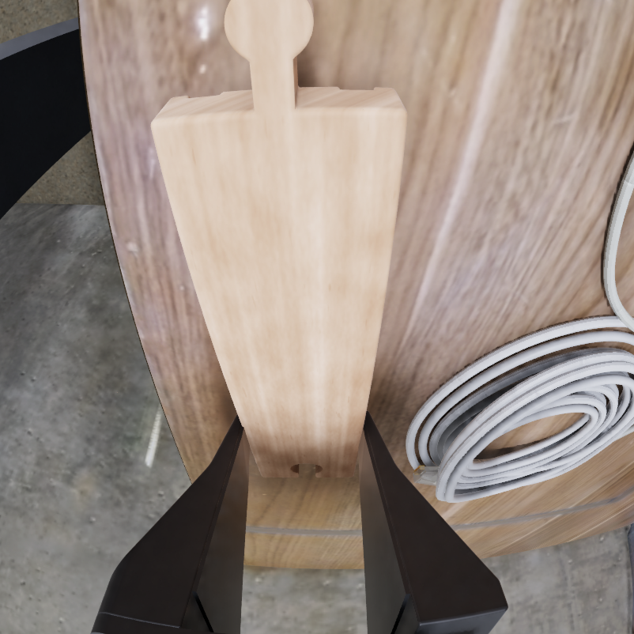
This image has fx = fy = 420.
As seen in the photo, which lies farther from the camera: the point at column 624, row 469 or the ethernet cable at column 577, row 383?
The point at column 624, row 469.
Determine the distance from the point at column 624, row 469 to the ethernet cable at column 577, row 383.
0.264 metres.
which one closer to camera, the point at column 297, row 179 or the point at column 232, row 397?
The point at column 297, row 179.
Does the gap between the lens and the point at column 410, row 316 exceed 0.4 metres? True or false?
False.
Which one is closer up, the point at column 276, row 288 or the point at column 285, row 567?
The point at column 276, row 288.
Determine the distance from the point at column 285, row 567 to the point at column 232, row 397.
0.539 metres.
